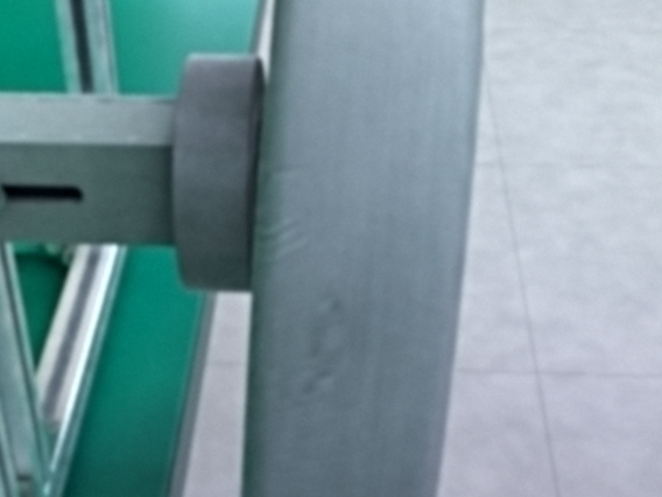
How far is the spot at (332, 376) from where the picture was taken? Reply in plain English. That's 0.20 m.
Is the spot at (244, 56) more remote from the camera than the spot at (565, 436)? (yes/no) no
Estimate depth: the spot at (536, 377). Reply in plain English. The camera is 1.77 m from the spot at (536, 377).
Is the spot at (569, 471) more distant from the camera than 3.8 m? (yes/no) no
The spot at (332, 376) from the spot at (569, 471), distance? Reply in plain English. Approximately 1.48 m.
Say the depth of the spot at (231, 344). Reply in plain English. I'd estimate 1.82 m.
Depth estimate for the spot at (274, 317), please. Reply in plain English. I'd say 0.20 m.
